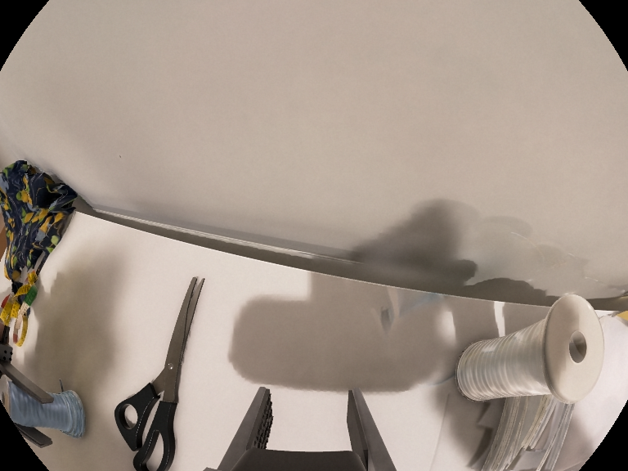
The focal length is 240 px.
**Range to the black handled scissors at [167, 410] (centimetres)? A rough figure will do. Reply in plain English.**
Around 14 cm.

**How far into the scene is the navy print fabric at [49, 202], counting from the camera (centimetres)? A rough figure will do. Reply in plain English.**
The navy print fabric at [49, 202] sits about 33 cm away.

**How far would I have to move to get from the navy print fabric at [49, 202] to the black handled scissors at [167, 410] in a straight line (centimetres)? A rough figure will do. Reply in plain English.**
approx 58 cm

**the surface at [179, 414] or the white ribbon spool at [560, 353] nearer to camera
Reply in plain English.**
The white ribbon spool at [560, 353], I think.

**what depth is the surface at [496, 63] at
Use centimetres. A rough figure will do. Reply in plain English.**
The camera is 7 cm from the surface at [496, 63].

